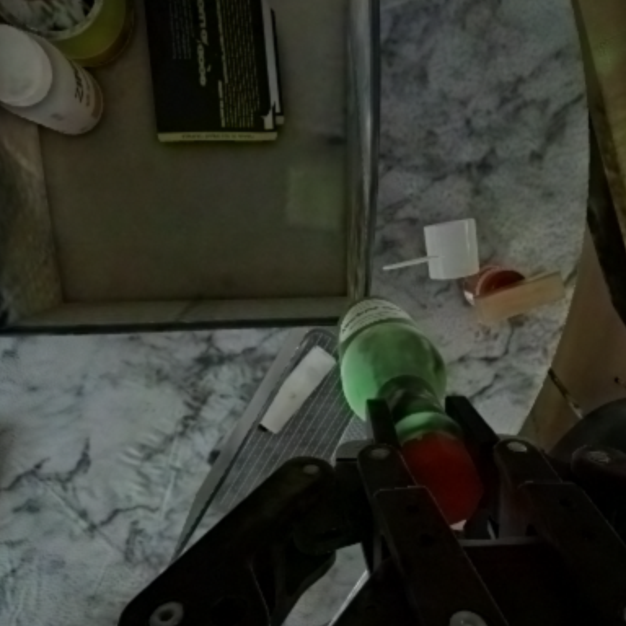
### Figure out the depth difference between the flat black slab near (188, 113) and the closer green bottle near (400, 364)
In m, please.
0.216

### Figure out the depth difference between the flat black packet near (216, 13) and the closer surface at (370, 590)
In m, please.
0.319

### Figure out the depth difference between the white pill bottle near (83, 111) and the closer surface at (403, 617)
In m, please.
0.309

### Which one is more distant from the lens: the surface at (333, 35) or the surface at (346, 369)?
surface at (333, 35)

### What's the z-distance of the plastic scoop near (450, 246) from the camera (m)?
0.406

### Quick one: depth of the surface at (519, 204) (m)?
0.445

